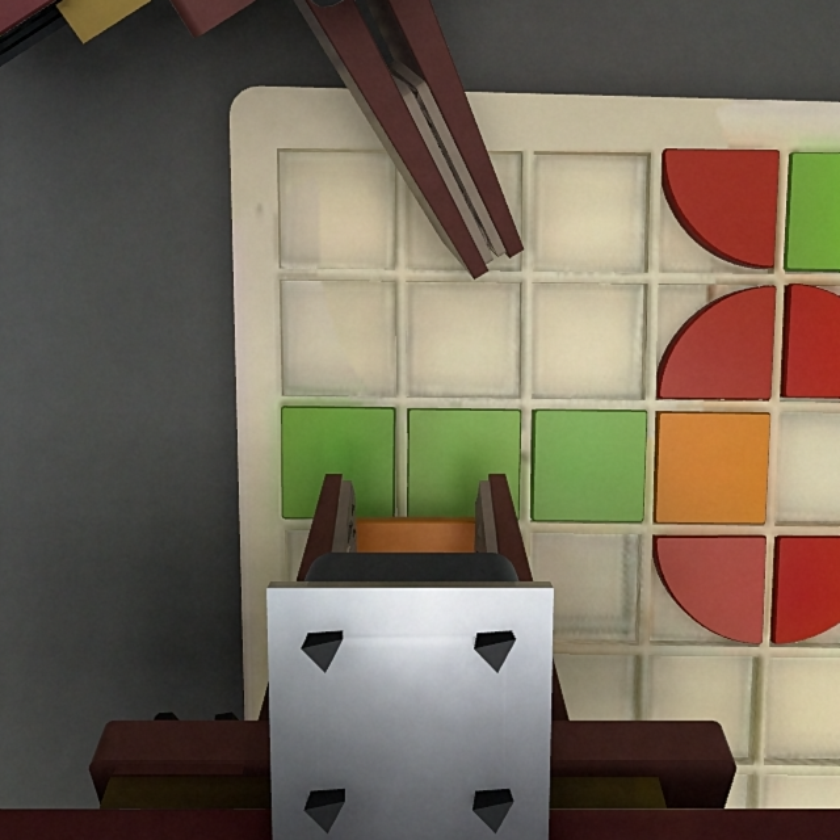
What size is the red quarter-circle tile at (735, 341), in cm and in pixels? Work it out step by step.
Actual size ≈ 2.3 cm
Edges: (670, 340), (774, 343)
Size in pixels = √((774 − 670)² + (343 − 340)²) = 104 px
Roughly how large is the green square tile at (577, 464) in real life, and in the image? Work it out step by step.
Actual size ≈ 2.6 cm
Edges: (530, 464), (645, 466)
Size in pixels = √((645 − 530)² + (466 − 464)²) = 115 px
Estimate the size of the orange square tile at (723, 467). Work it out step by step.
Actual size ≈ 2.6 cm
Edges: (653, 466), (767, 469)
Size in pixels = √((767 − 653)² + (469 − 466)²) = 114 px
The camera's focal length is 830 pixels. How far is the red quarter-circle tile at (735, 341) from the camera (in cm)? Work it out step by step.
Depth = focal length × actual size ÷ size in pixels = 830 × 2.3 ÷ 104 = 18.4 cm
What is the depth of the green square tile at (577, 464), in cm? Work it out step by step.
Depth = focal length × actual size ÷ size in pixels = 830 × 2.6 ÷ 115 = 18.8 cm
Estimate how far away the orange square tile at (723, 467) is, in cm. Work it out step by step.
Depth = focal length × actual size ÷ size in pixels = 830 × 2.6 ÷ 114 = 18.9 cm
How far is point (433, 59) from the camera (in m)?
0.15
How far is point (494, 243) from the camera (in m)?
0.17
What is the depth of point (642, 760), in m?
0.10
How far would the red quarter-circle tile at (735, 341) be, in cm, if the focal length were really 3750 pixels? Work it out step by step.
Depth = focal length × actual size ÷ size in pixels = 3750 × 2.3 ÷ 104 = 82.9 cm
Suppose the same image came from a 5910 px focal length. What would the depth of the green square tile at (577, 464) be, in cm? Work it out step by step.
Depth = focal length × actual size ÷ size in pixels = 5910 × 2.6 ÷ 115 = 133.6 cm
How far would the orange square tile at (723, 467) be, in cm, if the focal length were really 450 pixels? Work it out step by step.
Depth = focal length × actual size ÷ size in pixels = 450 × 2.6 ÷ 114 = 10.3 cm
